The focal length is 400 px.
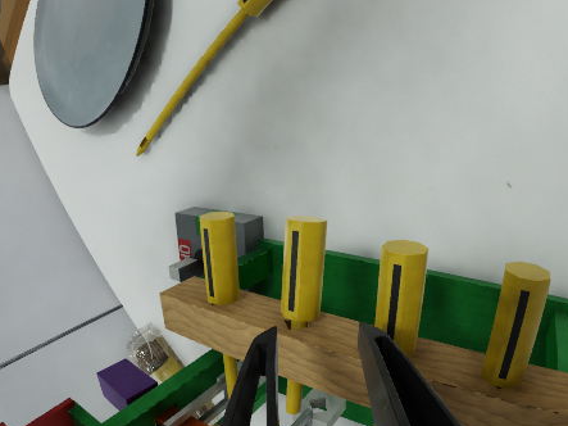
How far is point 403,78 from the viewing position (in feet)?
0.667

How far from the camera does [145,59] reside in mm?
310

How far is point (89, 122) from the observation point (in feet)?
1.100

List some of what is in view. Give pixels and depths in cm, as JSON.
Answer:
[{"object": "grey plate", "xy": [89, 39], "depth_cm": 34.0}, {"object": "yellow peg", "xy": [309, 268], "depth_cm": 15.8}]

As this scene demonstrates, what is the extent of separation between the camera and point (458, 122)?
0.631 feet

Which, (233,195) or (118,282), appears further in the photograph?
(118,282)

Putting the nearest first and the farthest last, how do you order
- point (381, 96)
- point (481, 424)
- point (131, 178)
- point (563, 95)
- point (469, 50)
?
point (481, 424) < point (563, 95) < point (469, 50) < point (381, 96) < point (131, 178)

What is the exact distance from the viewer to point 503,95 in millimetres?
176

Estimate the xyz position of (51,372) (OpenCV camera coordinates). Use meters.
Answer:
(-0.232, 0.151, 0.324)

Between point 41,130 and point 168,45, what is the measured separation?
0.893 feet

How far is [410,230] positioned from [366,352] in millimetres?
123

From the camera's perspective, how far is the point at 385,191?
22.4 cm

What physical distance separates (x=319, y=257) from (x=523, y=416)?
100mm

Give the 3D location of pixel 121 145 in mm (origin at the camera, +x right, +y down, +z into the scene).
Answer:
(-153, -67, 352)

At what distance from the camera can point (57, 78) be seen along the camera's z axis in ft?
1.242

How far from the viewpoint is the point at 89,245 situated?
432 millimetres

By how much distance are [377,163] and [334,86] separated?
0.052m

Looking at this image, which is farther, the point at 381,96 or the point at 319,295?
the point at 381,96
